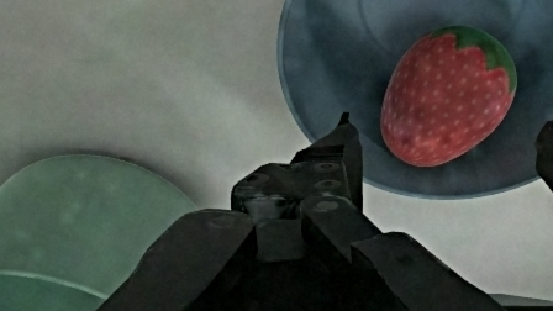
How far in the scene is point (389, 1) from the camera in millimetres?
224

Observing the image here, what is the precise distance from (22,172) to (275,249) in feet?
0.688

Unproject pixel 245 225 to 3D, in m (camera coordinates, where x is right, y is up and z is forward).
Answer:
(-0.005, -0.012, 0.109)

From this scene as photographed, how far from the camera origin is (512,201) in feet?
0.930

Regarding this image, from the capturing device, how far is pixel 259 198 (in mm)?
131

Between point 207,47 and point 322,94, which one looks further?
point 207,47

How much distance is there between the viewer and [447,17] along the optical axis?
0.738ft

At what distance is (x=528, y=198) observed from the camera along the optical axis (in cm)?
28.1

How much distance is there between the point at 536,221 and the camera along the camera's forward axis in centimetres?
29.0

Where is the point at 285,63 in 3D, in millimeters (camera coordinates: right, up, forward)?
(3, 29, 190)

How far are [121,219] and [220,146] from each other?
55mm

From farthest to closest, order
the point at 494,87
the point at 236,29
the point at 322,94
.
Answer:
the point at 236,29
the point at 322,94
the point at 494,87

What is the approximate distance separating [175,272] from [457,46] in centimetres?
14.6

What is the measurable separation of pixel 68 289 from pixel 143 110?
0.133m

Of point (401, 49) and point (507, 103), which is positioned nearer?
point (507, 103)

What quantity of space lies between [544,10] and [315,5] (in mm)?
87

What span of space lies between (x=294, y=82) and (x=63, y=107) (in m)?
0.128

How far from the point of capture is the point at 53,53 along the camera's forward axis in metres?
0.262

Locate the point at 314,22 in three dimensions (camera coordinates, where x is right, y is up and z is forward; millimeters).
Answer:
(15, 51, 230)

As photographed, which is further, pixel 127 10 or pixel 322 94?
pixel 127 10

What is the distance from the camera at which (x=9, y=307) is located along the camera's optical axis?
325mm

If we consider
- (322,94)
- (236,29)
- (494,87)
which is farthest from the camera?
(236,29)

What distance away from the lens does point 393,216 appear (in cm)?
29.8
